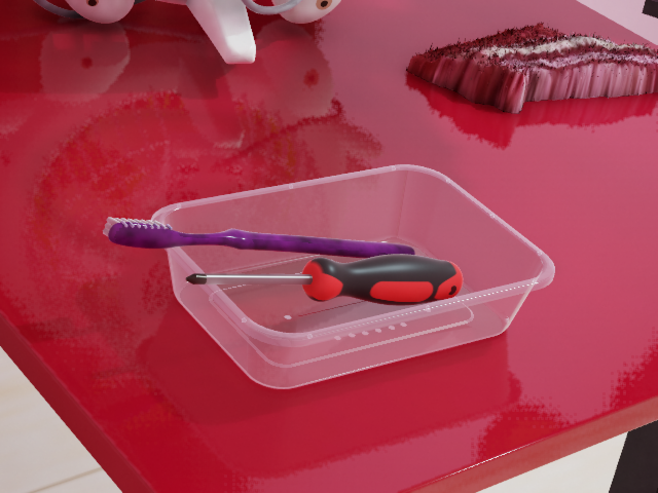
Tell me how far into the scene the purple toothbrush near (x=131, y=228) sits, measured from the camera. Give it in mm. Format: JSON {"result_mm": 687}
Report the depth value at the striped cloth near (x=569, y=73). Give it in mm. Format: JSON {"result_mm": 1012}
If you stretched a string from the striped cloth near (x=569, y=73) straight to the spot at pixel (x=472, y=5), how long would it be, in mm? Format: JSON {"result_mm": 149}
